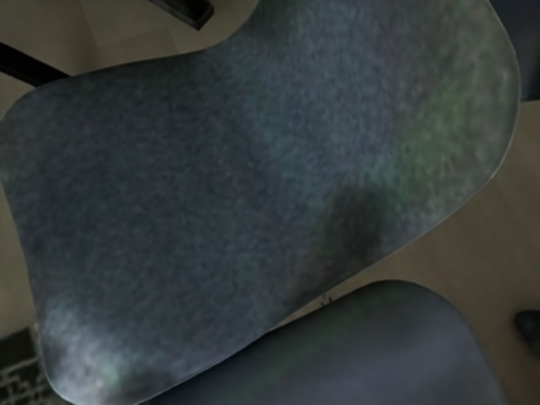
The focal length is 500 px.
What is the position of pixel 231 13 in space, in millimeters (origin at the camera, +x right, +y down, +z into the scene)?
(-105, -518, 1369)

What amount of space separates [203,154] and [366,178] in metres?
0.259

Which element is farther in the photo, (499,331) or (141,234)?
(499,331)

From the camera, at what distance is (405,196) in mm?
566

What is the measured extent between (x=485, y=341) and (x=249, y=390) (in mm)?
716

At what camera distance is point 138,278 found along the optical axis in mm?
667

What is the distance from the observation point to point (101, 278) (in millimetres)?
661

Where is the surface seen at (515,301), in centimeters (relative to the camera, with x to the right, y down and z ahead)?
(57.1, 23.0, 116.6)

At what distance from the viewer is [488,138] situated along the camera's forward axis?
0.433 metres

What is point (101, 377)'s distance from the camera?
0.606 m

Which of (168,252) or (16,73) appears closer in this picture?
(168,252)

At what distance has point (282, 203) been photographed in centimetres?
73.5

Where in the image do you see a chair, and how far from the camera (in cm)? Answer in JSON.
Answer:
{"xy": [143, 265], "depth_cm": 67.7}

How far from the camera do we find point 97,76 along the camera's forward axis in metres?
0.749

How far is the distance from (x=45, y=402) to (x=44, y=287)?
0.493m

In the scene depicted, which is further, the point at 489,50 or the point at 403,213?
the point at 403,213

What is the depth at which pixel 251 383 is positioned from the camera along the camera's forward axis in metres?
0.641

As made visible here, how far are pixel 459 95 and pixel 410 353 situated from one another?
1.192ft
